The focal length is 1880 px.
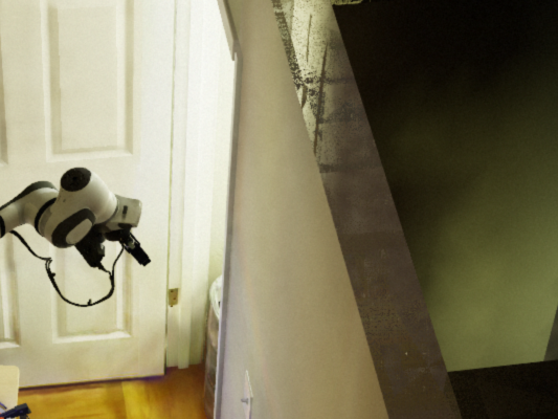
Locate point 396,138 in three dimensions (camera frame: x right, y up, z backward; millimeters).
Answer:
(242, 146, -3888)

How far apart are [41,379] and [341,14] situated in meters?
2.655

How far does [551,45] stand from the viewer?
377.7 centimetres

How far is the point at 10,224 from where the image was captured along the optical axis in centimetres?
417.9

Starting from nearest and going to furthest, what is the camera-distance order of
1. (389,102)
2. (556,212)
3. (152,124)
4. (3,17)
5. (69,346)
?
(389,102), (556,212), (3,17), (152,124), (69,346)

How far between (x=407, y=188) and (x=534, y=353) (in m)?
0.726

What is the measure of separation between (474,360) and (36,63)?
1.427 metres

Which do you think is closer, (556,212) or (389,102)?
(389,102)

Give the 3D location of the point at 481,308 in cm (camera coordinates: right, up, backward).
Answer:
(46.6, -22.8, -435.0)

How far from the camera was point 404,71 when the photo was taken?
375.3cm

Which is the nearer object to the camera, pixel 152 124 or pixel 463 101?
pixel 463 101

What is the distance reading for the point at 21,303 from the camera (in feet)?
18.594

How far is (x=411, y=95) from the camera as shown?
149.86 inches

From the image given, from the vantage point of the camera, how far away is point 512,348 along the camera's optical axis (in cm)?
448.3

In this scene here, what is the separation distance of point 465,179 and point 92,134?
1.509 metres

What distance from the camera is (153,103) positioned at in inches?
203.28

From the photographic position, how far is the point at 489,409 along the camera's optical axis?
3.080 m

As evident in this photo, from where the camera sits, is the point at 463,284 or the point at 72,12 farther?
the point at 72,12

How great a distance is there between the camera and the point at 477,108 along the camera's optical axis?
3.868m

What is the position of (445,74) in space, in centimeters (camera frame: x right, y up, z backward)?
(33.4, 27.0, -378.1)

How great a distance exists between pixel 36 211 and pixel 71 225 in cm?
9.7

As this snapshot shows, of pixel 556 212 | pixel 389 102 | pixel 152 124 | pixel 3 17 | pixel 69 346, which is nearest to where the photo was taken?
pixel 389 102

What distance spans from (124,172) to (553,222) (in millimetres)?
1570
